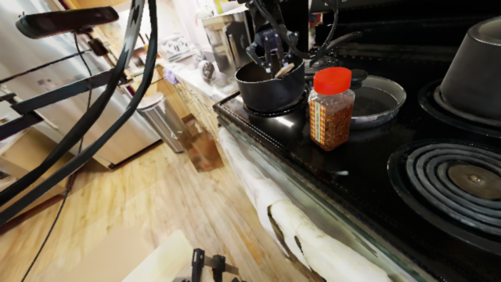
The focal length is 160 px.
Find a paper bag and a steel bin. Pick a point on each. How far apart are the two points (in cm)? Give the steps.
Paper bag: pixel (201, 159), depth ≈ 155.0 cm
Steel bin: pixel (167, 119), depth ≈ 168.8 cm
Offset in the image plane ≈ 56.0 cm
Depth offset = 168.8 - 155.0 = 13.8 cm
Distance = √(offset in the image plane² + depth offset²) = √(56.0² + 13.8²) = 57.7 cm
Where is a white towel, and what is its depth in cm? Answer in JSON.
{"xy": [265, 190], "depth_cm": 36.7}
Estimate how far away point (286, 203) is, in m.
0.349
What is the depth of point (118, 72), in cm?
12.3
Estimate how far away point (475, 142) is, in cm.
27.5
